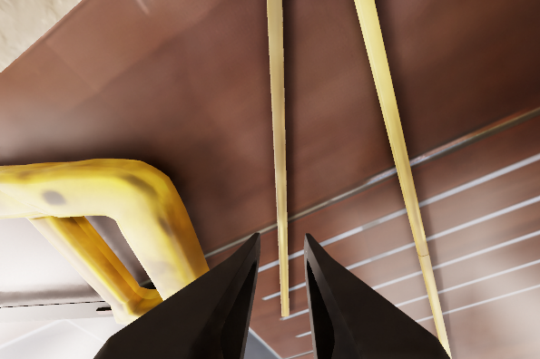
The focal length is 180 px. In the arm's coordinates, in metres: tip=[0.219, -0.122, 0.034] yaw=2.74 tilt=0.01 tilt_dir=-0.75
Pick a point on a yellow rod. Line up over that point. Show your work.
Yellow rod: at (276, 23)
Where the gripper would land: (283, 225)
Gap right in the picture ≈ -0.004 m
Gap up in the picture ≈ 0.115 m
Picture right, in the arm's axes = (cos(yaw), sin(yaw)) = (cos(2.74), sin(2.74)) = (-0.920, 0.391)
Picture up, in the arm's axes = (-sin(yaw), cos(yaw)) = (-0.391, -0.920)
Move = gap right × picture right + gap up × picture up = -0.004 × (-0.920, 0.391) + 0.115 × (-0.391, -0.920) = (-0.041, -0.107) m
Goal = tip + move = (0.219, -0.122) + (-0.041, -0.107) = (0.178, -0.229) m
Distance to move = √((-0.041)² + (-0.107)²) = 0.115 m
Lined up before moving (within 0.02 m)? 0.115 ≥ 0.02, so no
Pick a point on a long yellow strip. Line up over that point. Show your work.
Long yellow strip: at (437, 319)
Where the gripper would land: (283, 225)
Gap right in the picture ≈ 0.151 m
Gap up in the picture ≈ -0.107 m
Picture right, in the arm's axes = (cos(yaw), sin(yaw)) = (cos(2.74), sin(2.74)) = (-0.920, 0.391)
Picture up, in the arm's axes = (-sin(yaw), cos(yaw)) = (-0.391, -0.920)
Move = gap right × picture right + gap up × picture up = 0.151 × (-0.920, 0.391) + (-0.107) × (-0.391, -0.920) = (-0.097, 0.157) m
Goal = tip + move = (0.219, -0.122) + (-0.097, 0.157) = (0.122, 0.035) m
Distance to move = √((-0.097)² + 0.157²) = 0.185 m
Lined up before moving (within 0.02 m)? 0.185 ≥ 0.02, so no
